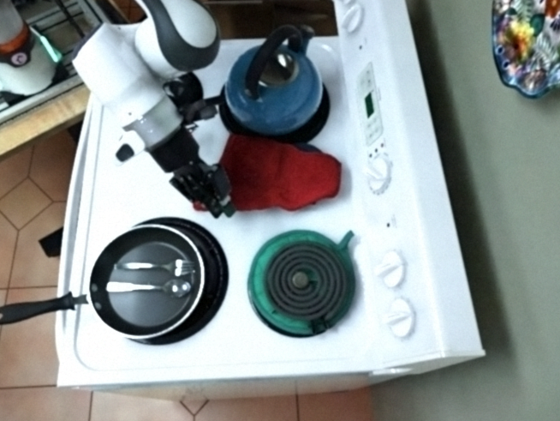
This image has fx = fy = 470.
Question: Taking depth into account, what's the distance between the blue kettle seen at column 293, row 99 and the black frying pan seen at column 139, row 312, in centimetres? A rough figure will do. Leave out the unit.
Answer: 49

Question: Taking depth into account, what's the distance between point column 276, row 315 and the metal spoon seen at column 182, row 289, in centimetres? A rough figure will do. Leave out the unit.
Answer: 18

Question: Taking depth into account, what's the distance between the red cloth seen at column 266, row 179 and the stove knob seen at column 386, row 272, in centimetres? A rough figure will do. Leave out the unit.
Answer: 34

Question: Taking depth into account, what's the distance between point column 279, row 223 and point column 290, row 114, in centimetres? A rough figure will do. Leave out the unit.
Answer: 22

